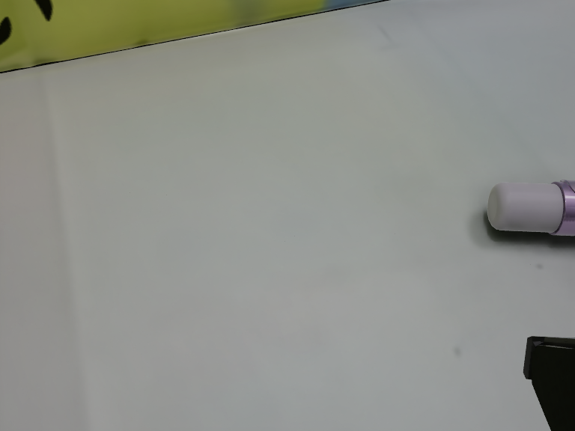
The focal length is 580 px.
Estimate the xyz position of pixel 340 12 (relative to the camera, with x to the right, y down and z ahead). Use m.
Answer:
(0.040, -0.156, 0.447)

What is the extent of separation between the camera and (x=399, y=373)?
0.259m

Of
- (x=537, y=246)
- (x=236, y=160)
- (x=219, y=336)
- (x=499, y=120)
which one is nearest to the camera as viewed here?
(x=219, y=336)

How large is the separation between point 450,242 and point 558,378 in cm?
24.6

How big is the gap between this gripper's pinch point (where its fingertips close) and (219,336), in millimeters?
194

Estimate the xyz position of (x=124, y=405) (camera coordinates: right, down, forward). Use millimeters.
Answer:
(-68, 79, 244)

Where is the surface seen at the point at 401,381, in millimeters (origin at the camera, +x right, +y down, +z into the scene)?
(50, 73, 256)

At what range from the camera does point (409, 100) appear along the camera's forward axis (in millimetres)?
382

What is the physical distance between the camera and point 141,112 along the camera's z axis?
1.192 feet

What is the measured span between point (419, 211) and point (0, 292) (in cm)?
21.7

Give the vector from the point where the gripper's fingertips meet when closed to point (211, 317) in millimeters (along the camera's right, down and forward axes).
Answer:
(-27, 29, 196)

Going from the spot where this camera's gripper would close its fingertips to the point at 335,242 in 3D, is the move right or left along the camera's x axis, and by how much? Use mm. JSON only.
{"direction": "right", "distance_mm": 34}

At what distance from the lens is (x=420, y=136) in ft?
1.180

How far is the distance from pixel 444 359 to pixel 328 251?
78mm

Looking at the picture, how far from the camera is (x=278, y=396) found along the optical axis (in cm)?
25.0

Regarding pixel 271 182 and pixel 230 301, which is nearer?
pixel 230 301

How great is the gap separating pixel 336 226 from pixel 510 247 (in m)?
0.092

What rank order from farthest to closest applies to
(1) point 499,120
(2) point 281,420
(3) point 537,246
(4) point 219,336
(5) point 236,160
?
(1) point 499,120, (5) point 236,160, (3) point 537,246, (4) point 219,336, (2) point 281,420

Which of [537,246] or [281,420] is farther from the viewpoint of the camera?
[537,246]

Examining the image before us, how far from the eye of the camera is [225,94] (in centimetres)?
37.8

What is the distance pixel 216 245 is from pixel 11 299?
10.0cm

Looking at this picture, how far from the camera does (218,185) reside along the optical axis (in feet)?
1.072

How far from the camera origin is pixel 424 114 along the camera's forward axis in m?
0.373

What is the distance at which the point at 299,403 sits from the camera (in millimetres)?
248

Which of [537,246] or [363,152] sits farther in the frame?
[363,152]

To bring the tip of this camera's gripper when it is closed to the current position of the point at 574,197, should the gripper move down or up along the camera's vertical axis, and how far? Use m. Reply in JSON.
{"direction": "up", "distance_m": 0.028}

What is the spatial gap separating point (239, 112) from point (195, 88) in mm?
37
